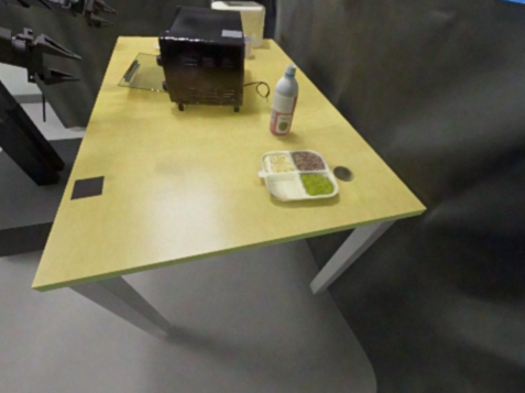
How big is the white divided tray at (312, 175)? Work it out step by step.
Physical size ≈ 19.2 cm
Opposite edges: (257, 176), (332, 174)
Apparent size = √((332 - 257)² + (176 - 174)²) = 75 px
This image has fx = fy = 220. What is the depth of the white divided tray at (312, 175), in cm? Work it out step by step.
Depth = focal length · physical size / apparent size = 220 · 19.2 / 75 = 56.3 cm
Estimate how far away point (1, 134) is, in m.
0.88
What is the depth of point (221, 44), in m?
0.60
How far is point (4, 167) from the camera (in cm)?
115.0
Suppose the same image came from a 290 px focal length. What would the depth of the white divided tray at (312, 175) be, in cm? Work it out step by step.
Depth = focal length · physical size / apparent size = 290 · 19.2 / 75 = 74.2 cm
